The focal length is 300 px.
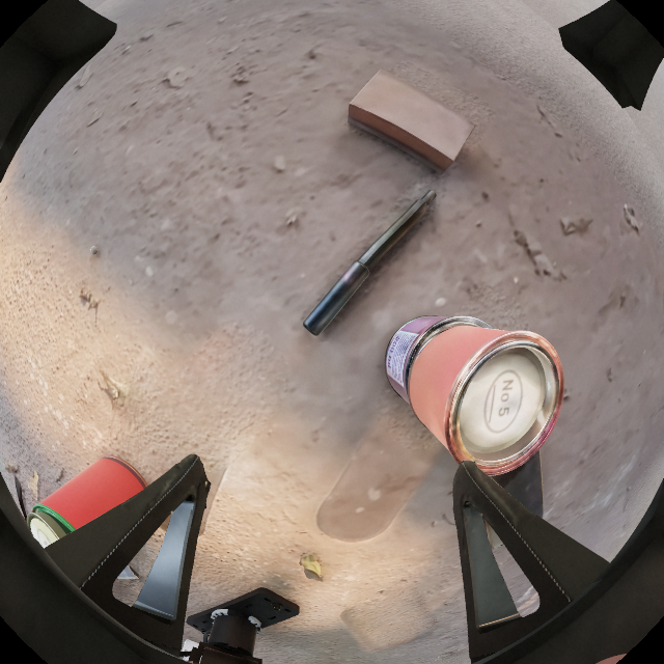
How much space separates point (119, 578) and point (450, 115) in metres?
0.725

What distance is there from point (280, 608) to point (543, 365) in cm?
40.5

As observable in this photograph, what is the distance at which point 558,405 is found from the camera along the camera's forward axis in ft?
0.446

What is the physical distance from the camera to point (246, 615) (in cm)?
26.9

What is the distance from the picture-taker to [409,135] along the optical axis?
21.5 centimetres

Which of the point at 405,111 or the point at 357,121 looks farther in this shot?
the point at 357,121

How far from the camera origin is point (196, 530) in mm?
80

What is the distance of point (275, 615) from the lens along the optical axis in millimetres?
271

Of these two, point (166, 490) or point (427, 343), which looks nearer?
point (166, 490)

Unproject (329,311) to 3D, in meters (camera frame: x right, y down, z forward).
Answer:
(-0.002, -0.016, 0.236)

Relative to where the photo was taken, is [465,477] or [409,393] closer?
[465,477]

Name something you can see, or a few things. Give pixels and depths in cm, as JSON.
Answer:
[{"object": "purple paint can", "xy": [396, 365], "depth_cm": 22.1}, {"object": "small paint can", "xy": [467, 409], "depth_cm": 13.9}, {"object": "brown block", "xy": [443, 134], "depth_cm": 21.0}]

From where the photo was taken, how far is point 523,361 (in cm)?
13.6

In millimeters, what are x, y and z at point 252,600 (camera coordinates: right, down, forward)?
(-101, 343, 267)

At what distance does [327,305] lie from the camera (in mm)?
236

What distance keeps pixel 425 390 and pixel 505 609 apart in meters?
0.122

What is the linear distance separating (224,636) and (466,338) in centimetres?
44.0

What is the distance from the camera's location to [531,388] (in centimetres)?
13.9
